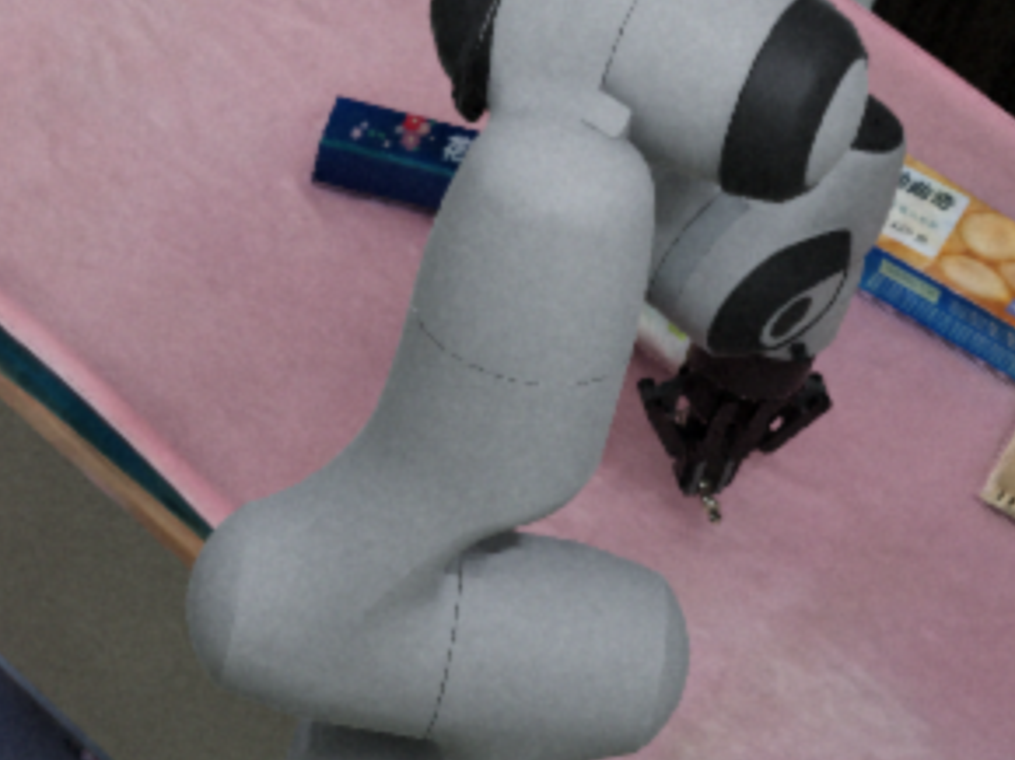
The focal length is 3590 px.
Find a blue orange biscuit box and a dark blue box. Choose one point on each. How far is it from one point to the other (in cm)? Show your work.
Blue orange biscuit box: pixel (974, 260), depth: about 252.6 cm
Dark blue box: pixel (355, 127), depth: about 251.5 cm
Gap across the image: about 44.5 cm
Depth gap = 252.6 - 251.5 = 1.1 cm
Straight-line distance = sqrt(gap across the image^2 + depth gap^2) = sqrt(44.5^2 + 1.1^2) = 44.5 cm
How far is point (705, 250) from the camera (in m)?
2.068
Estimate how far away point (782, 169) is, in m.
1.690
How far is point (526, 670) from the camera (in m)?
1.778
